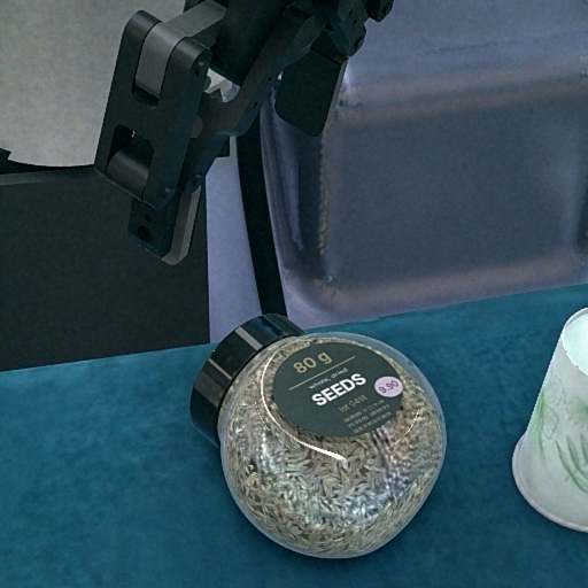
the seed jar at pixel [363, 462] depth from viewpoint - 58 cm.
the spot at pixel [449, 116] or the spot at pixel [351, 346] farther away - The spot at pixel [449, 116].
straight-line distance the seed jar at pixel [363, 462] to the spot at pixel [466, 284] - 41 cm.
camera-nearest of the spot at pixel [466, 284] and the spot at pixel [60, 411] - The spot at pixel [60, 411].
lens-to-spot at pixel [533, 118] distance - 90 cm.
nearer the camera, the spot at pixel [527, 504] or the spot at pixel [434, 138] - The spot at pixel [527, 504].
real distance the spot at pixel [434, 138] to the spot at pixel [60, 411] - 32 cm.
